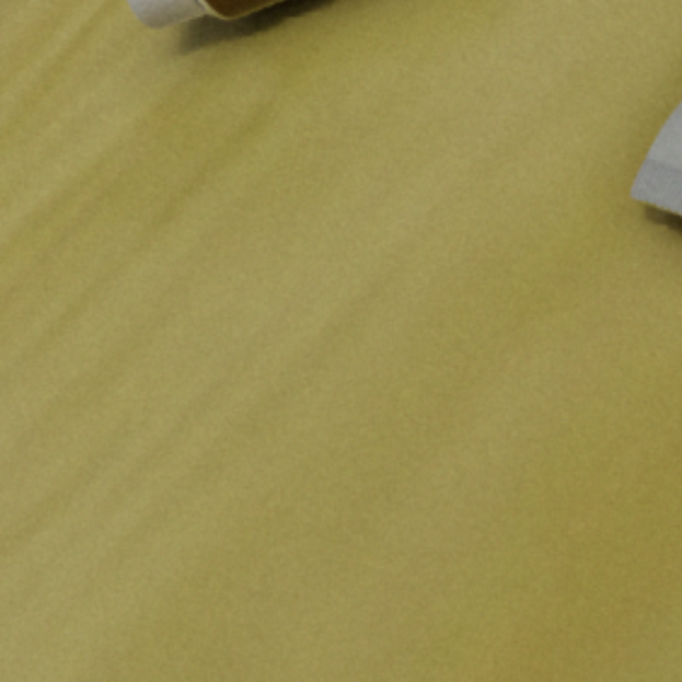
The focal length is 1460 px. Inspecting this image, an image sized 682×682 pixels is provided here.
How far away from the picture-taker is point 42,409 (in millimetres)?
147

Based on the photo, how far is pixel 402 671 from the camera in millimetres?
99

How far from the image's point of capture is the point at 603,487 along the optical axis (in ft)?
0.32

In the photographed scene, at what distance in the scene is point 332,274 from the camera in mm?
132

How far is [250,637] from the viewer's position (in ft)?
0.36

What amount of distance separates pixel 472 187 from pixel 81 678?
5.2 cm

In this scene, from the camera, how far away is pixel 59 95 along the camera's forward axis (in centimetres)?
19.5

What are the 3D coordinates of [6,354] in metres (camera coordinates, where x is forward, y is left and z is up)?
(0.159, 0.036, -0.001)

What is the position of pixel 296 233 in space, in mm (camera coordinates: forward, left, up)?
(140, 4, 10)

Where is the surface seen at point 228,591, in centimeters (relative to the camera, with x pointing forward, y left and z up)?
(11.4, 0.9, -1.9)

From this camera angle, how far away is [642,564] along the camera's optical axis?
9.2 centimetres

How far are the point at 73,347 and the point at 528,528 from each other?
0.217ft

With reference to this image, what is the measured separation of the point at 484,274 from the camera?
119mm

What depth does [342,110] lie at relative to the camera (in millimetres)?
149

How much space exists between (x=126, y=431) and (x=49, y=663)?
2.3cm

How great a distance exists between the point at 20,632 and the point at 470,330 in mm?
46

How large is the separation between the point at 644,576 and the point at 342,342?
0.134 ft
